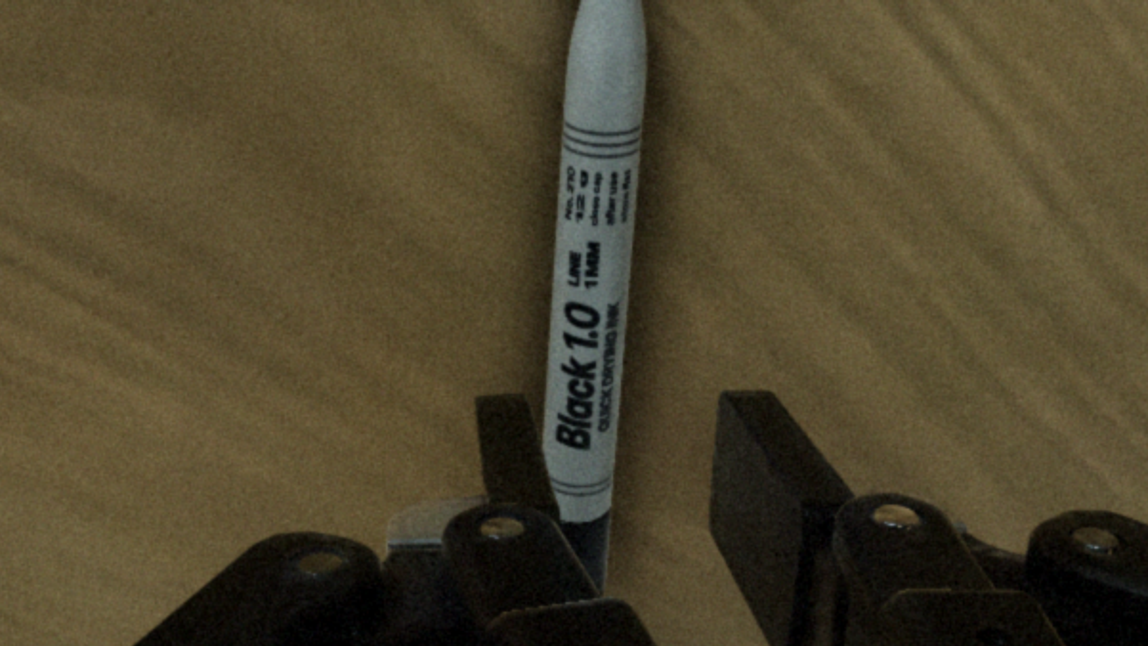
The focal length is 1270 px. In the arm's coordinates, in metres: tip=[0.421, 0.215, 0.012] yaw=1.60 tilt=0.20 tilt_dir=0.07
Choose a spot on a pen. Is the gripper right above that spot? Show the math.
Pen: pixel (581, 243)
Where the gripper would land: (594, 377)
Error right in the picture ≈ -0.003 m
Error up in the picture ≈ 0.022 m
Picture right, in the arm's axes = (cos(yaw), sin(yaw)) = (cos(1.60), sin(1.60)) = (-0.029, 1.000)
Picture up, in the arm's axes = (-sin(yaw), cos(yaw)) = (-1.000, -0.029)
Move = error right × picture right + error up × picture up = -0.003 × (-0.029, 1.000) + 0.022 × (-1.000, -0.029) = (-0.022, -0.004) m
New position = tip + move = (0.421, 0.215) + (-0.022, -0.004) = (0.399, 0.211) m
Length of the move = √((-0.022)² + (-0.004)²) = 0.022 m
Lined up (within 0.02 m)? 0.022 ≥ 0.02, so no
